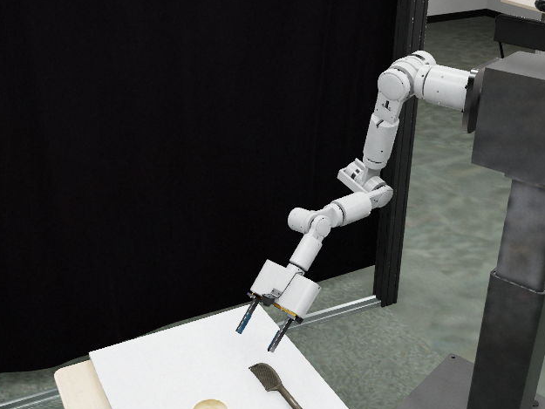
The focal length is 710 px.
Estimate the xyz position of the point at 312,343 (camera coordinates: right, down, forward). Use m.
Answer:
(0.163, 0.565, 2.873)

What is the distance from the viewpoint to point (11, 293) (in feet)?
8.009

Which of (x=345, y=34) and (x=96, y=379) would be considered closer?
(x=96, y=379)

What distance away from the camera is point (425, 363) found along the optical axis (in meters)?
2.768

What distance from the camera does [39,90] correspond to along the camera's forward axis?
2.255 meters

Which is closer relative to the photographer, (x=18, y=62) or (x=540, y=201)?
(x=540, y=201)

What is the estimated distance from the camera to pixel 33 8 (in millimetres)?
2158

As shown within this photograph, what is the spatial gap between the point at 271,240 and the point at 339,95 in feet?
2.144

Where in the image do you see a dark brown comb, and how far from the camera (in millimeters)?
[272, 381], 1739 millimeters

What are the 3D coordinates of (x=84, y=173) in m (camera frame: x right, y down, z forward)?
(-0.654, -0.106, 2.445)

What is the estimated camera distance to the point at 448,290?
3.206 m

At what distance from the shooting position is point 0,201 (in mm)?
2323

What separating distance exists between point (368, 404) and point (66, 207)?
1.285 meters

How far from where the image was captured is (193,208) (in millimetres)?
2682

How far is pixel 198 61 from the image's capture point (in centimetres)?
248.7

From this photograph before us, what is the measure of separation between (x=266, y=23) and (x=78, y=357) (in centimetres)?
142.6

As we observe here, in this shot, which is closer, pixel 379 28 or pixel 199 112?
pixel 199 112

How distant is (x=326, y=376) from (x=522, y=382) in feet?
3.334
